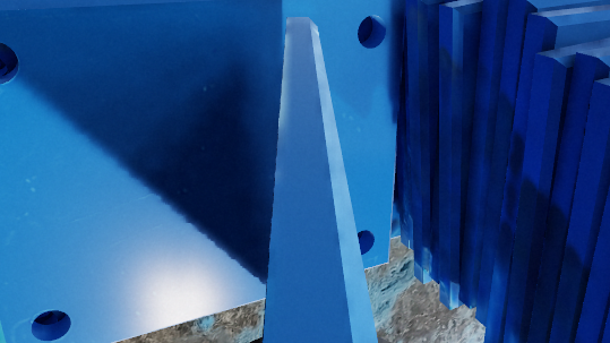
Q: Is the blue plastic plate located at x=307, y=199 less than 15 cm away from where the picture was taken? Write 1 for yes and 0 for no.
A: 0
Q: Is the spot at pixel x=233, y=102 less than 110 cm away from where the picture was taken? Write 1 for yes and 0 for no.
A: 1
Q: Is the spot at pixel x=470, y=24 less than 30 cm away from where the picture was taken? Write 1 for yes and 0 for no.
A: 0
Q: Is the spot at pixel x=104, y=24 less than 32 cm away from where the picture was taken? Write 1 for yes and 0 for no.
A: 0
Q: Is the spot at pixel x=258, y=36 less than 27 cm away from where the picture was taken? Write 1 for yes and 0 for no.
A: 0
